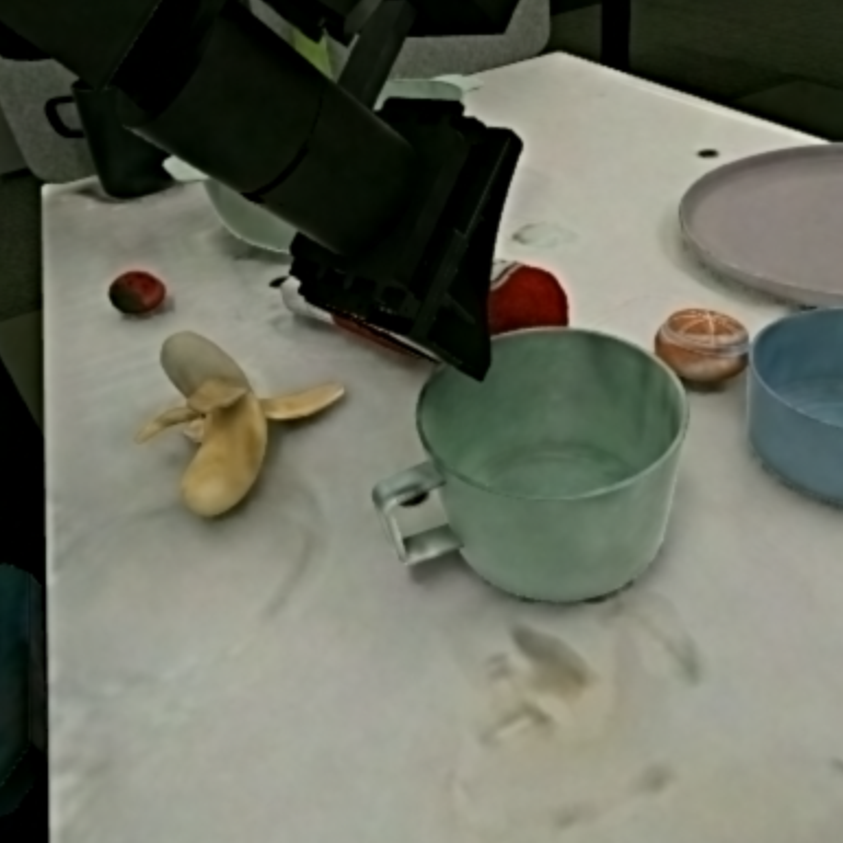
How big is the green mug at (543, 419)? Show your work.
True size ≈ 14.1 cm
Edge pixels: (498, 586), (569, 326)
Size in the image = √((569 - 498)² + (586 - 326)²) = 270 px
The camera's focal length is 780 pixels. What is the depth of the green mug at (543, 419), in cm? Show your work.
Distance = focal length × true size / size in the image = 780 × 14.1 / 270 = 40.7 cm
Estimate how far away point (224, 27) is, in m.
0.25
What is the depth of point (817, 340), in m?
0.46
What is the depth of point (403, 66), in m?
1.09
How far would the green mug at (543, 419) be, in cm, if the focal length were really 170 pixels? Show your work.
Distance = focal length × true size / size in the image = 170 × 14.1 / 270 = 8.9 cm
